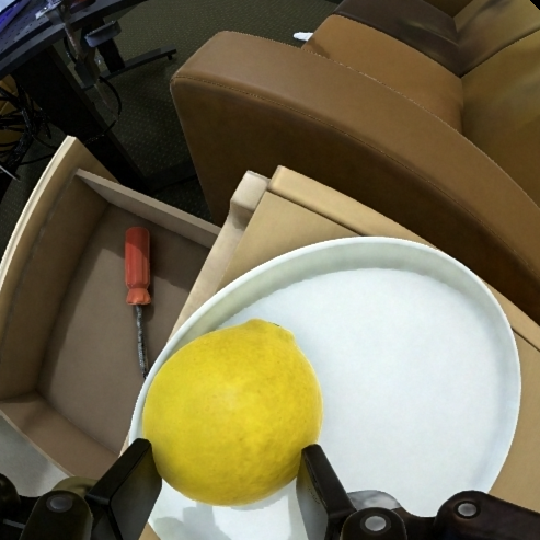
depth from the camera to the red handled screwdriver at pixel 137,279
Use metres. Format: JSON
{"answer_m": 0.282}
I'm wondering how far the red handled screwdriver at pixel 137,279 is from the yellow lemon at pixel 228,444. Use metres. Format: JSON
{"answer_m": 0.264}
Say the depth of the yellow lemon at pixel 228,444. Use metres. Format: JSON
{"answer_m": 0.061}
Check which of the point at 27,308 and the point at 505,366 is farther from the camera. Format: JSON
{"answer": "point at 27,308"}
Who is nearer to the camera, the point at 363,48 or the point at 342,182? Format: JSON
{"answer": "point at 342,182"}
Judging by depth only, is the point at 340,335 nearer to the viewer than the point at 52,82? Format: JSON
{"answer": true}
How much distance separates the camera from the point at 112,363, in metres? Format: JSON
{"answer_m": 0.291}
